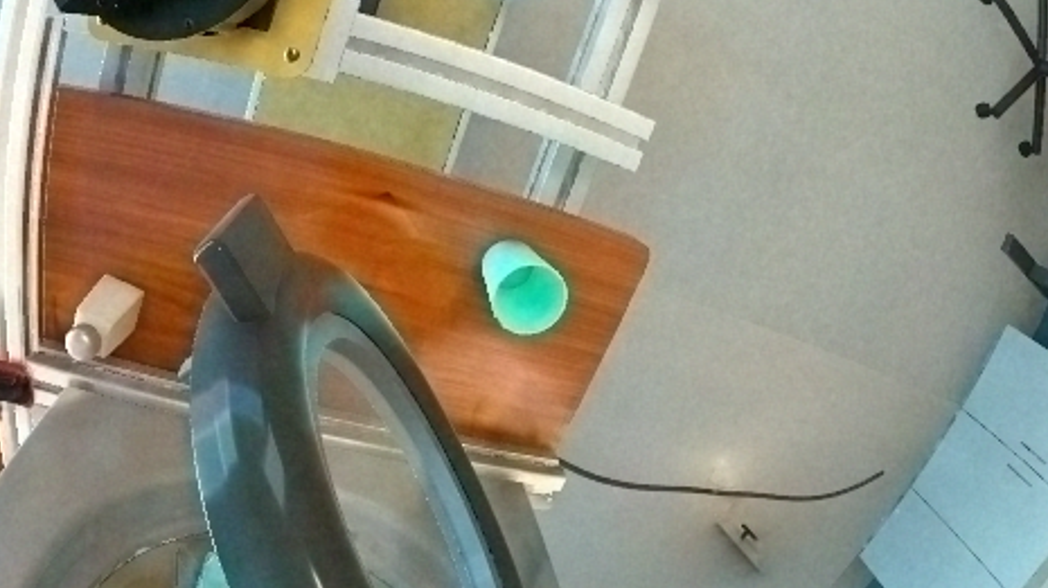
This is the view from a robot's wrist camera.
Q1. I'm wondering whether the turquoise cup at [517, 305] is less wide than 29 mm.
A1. No

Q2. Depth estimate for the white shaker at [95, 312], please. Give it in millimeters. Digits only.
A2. 332

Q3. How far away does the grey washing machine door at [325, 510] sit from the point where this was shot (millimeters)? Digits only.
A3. 120

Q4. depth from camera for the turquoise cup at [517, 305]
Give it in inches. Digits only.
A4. 15.8

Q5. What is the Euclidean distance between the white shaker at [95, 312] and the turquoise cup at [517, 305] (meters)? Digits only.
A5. 0.295

